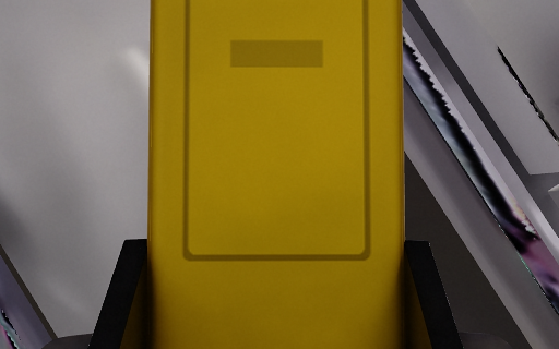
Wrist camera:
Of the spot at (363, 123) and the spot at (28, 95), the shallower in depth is the spot at (363, 123).
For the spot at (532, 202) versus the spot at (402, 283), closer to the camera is the spot at (402, 283).
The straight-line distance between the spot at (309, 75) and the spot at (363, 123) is 0.019 m.
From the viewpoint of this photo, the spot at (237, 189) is 0.140 m away.
